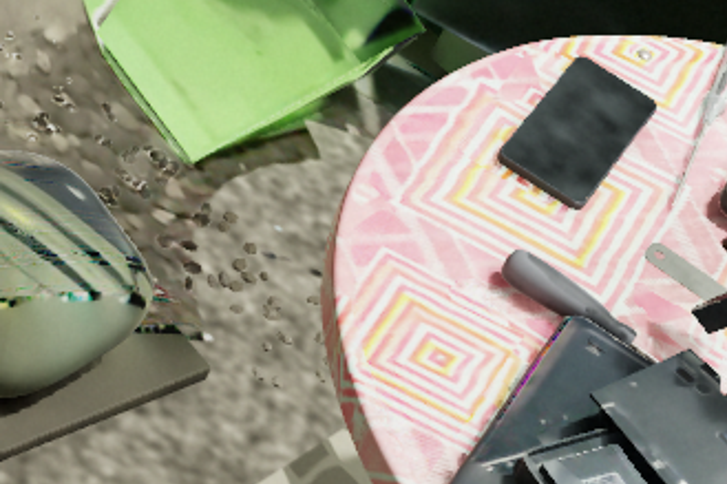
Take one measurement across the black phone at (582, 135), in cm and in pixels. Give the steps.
Physical span ≈ 7.2 cm
Endpoints: (539, 103), (616, 161)
Span in pixels = √((616 − 539)² + (161 − 103)²) = 96 px
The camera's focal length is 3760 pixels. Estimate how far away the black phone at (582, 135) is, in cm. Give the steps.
Depth = focal length × physical span ÷ span in pixels = 3760 × 7.2 ÷ 96 = 282.0 cm
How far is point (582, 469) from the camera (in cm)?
248.5
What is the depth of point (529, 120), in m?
2.800
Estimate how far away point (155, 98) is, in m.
3.712
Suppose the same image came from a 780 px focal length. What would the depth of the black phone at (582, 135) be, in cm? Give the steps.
Depth = focal length × physical span ÷ span in pixels = 780 × 7.2 ÷ 96 = 58.5 cm
